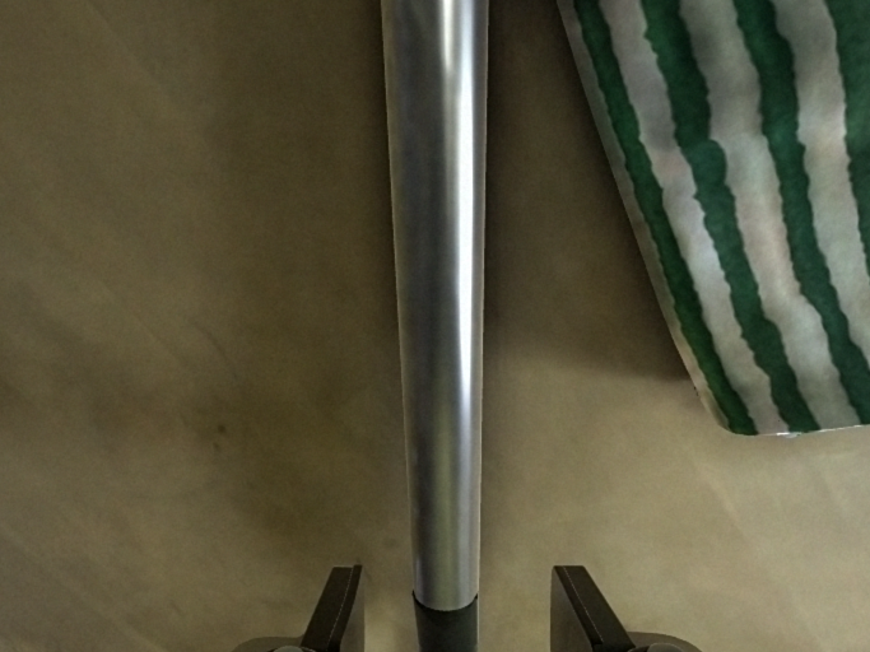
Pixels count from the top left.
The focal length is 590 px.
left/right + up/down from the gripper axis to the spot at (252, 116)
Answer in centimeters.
4.5 cm left; 10.7 cm up
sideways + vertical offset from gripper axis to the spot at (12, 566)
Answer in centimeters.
14.8 cm left; 1.8 cm down
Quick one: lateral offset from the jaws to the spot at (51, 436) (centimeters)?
11.7 cm left
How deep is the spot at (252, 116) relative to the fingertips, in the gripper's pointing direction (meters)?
~0.006 m
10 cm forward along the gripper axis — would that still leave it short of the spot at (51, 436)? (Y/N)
N
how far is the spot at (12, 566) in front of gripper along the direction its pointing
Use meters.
~0.068 m
